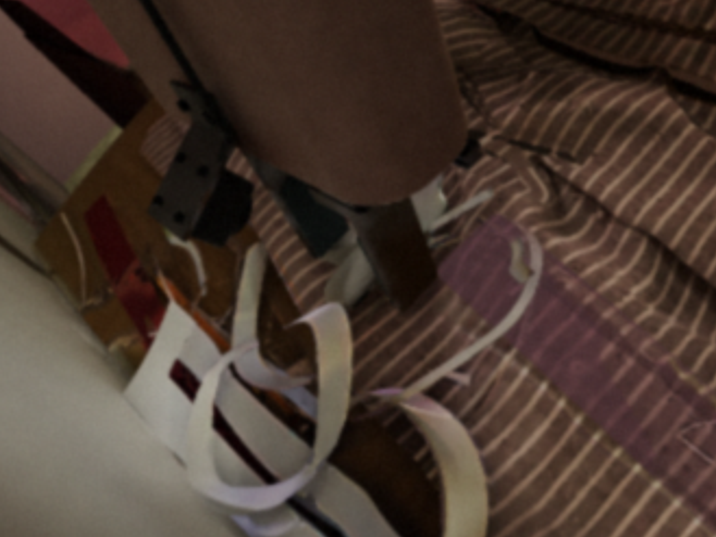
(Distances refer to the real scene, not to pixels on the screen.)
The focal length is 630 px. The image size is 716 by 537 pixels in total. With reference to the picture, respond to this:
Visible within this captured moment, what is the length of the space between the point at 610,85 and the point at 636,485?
19.9 centimetres

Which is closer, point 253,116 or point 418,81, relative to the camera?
point 418,81

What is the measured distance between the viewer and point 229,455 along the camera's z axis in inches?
10.66

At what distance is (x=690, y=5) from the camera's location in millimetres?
314

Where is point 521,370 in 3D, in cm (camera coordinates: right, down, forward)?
(6.2, 3.9, 23.3)

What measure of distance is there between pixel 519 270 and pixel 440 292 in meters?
0.053

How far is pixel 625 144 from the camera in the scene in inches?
10.73

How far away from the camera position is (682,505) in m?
0.185

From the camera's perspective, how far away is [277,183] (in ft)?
0.839

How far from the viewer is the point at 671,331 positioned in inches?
8.43

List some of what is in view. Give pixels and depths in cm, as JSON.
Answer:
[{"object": "long dark red strip", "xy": [120, 277], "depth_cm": 40.9}, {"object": "curved white strip", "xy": [244, 309], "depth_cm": 33.5}]

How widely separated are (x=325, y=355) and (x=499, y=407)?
69 mm

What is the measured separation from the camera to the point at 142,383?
31.9 cm

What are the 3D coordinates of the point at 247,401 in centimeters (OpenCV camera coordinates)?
(-4.9, 5.8, 27.1)

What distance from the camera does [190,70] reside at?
0.162 meters

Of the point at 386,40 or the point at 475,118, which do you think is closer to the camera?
the point at 386,40

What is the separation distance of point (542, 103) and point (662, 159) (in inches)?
2.60

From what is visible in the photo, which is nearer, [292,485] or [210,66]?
[210,66]
